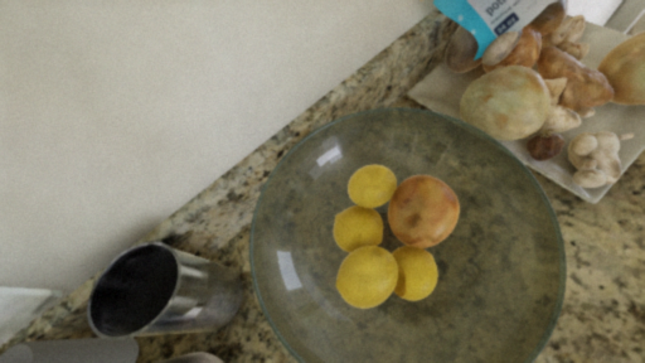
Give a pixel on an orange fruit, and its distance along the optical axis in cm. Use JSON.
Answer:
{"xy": [413, 202], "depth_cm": 29.6}

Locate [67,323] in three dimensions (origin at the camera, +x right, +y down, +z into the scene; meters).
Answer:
(-0.284, 0.158, 0.306)

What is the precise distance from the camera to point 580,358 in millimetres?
280

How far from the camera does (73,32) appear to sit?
17.1 cm

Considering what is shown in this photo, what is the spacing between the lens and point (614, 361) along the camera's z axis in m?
0.28

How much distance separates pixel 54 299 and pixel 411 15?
0.54m

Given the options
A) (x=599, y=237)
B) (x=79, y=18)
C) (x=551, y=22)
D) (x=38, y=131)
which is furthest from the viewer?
(x=551, y=22)

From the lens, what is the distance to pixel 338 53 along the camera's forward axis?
32.9 centimetres

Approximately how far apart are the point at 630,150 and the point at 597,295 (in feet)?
0.59

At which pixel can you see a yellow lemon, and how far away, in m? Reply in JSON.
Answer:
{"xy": [362, 189], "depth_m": 0.317}

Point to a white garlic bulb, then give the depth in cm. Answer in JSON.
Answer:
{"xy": [590, 159], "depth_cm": 31.9}

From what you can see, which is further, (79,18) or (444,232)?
(444,232)

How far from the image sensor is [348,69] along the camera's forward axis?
361 millimetres

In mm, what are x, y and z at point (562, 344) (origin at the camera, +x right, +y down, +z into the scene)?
(251, 171, 288)

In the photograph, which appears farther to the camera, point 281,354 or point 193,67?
point 281,354

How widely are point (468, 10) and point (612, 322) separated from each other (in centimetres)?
38.5

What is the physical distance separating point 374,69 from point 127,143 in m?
0.29

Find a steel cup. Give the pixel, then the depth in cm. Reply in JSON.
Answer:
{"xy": [121, 309], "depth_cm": 28.4}

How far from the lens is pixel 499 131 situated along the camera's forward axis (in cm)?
33.8

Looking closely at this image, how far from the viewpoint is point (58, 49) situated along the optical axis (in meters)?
0.17

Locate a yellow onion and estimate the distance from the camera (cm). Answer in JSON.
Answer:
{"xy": [517, 101], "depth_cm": 31.4}

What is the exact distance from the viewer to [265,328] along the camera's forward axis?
34.8 centimetres
